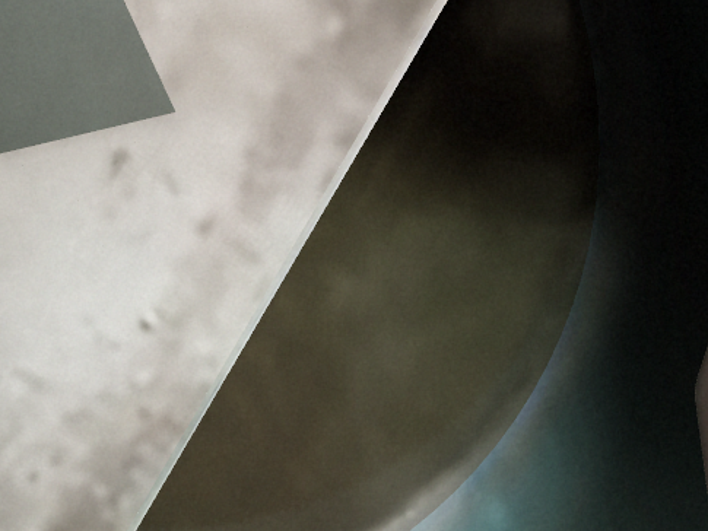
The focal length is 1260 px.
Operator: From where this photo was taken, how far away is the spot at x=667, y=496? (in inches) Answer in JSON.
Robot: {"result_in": 15.6}
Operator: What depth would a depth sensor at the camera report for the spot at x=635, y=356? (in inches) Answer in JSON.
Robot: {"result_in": 16.8}
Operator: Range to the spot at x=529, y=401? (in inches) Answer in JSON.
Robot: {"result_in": 18.8}
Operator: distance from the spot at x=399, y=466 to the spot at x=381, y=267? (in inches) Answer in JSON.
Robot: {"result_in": 3.2}
